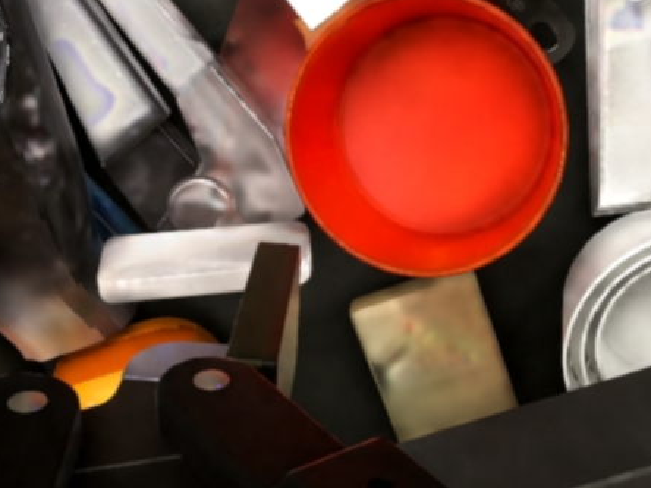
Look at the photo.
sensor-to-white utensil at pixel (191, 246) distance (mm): 305
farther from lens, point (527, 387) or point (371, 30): point (527, 387)
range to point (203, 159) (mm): 322
